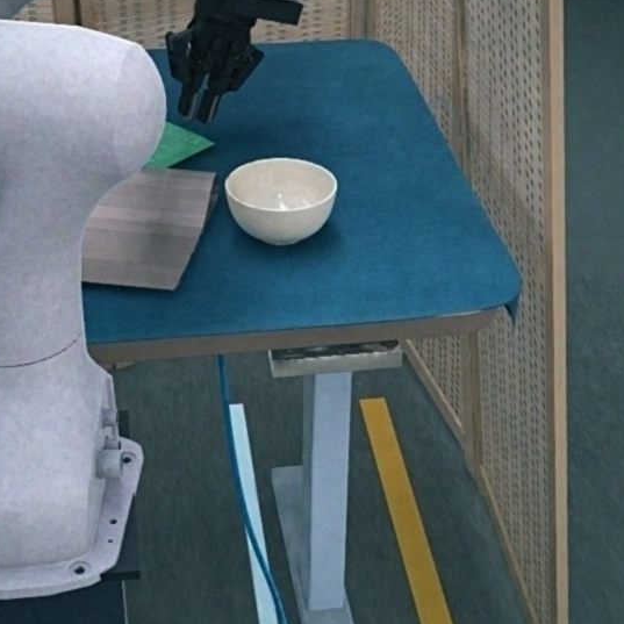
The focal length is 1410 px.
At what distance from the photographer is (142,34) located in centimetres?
225.0

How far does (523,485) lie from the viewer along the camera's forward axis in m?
1.93

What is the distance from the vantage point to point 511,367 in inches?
74.74

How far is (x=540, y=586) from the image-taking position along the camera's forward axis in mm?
1899

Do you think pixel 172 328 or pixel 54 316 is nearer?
pixel 54 316

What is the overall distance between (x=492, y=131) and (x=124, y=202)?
0.54 m

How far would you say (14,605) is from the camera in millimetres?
1158

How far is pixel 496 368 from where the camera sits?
2009 millimetres

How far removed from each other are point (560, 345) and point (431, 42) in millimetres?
671

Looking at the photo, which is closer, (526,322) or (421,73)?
(526,322)

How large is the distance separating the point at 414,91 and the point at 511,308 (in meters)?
0.50

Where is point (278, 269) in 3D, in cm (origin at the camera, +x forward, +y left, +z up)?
(144.5, 3.5, 4.4)

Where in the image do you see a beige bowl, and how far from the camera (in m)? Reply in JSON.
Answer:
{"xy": [273, 206], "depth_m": 1.530}

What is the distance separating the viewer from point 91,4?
216.9 cm

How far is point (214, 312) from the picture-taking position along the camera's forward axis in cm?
137.5

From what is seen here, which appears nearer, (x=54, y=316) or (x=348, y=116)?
(x=54, y=316)

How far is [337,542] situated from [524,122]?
2.132 feet

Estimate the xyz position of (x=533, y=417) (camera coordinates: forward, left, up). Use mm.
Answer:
(1798, -283, -135)
